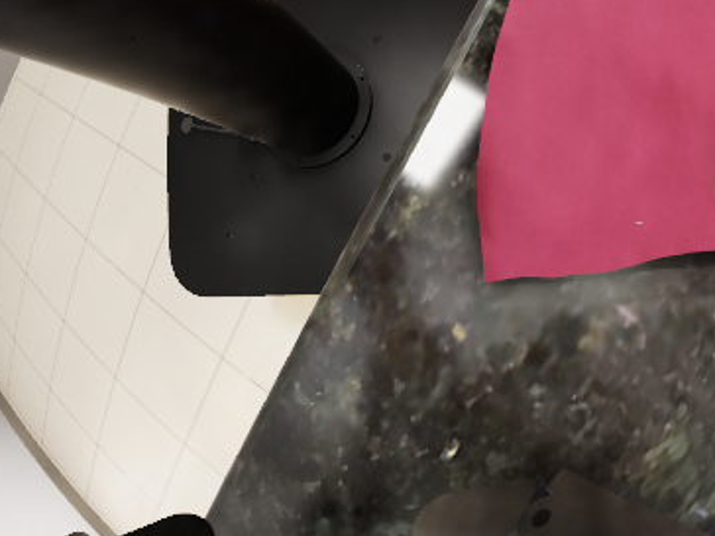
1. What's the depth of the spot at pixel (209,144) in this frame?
0.702 metres.
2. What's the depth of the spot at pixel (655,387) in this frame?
0.124 metres.
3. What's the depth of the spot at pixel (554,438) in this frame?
0.137 metres.
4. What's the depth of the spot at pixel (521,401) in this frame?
0.140 metres.
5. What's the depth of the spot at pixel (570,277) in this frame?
0.134 metres.
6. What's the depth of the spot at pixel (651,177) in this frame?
0.116 metres.
